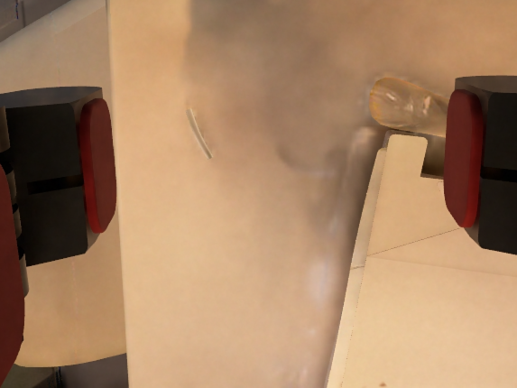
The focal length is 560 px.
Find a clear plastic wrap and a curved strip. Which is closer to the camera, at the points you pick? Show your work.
Clear plastic wrap: at (401, 113), depth ≈ 30.6 cm
Curved strip: at (197, 132), depth ≈ 34.3 cm
Depths: 30.6 < 34.3
Closer to the camera: clear plastic wrap
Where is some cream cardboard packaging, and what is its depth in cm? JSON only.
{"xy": [360, 239], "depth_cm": 32.0}
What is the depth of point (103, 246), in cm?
67.4
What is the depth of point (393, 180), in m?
0.307
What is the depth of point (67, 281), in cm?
69.2
